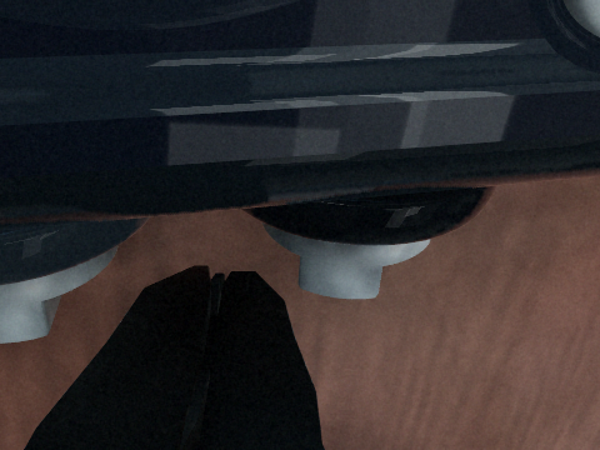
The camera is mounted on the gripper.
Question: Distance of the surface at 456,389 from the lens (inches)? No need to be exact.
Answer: Somewhere near 6 inches.

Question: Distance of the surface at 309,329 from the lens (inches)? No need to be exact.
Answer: Somewhere near 5 inches.

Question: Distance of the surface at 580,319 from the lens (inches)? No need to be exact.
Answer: Somewhere near 6 inches.

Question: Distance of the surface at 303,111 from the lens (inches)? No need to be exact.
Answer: Somewhere near 2 inches.

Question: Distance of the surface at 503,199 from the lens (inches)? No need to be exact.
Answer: Somewhere near 5 inches.

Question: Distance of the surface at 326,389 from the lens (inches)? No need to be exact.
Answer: Somewhere near 6 inches.

